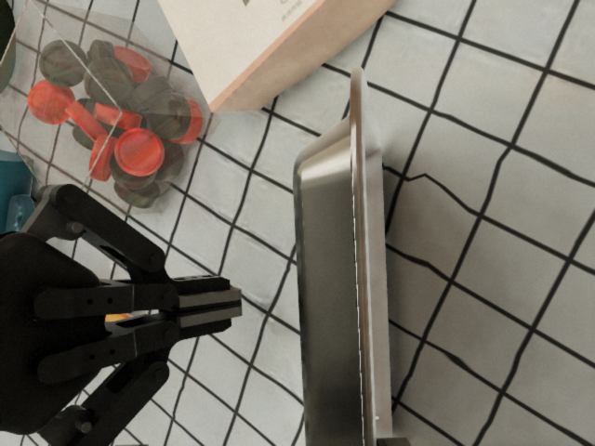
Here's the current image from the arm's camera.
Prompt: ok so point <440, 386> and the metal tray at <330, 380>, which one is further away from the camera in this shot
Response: point <440, 386>

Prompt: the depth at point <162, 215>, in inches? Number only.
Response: 18.7

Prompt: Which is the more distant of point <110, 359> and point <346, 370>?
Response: point <110, 359>

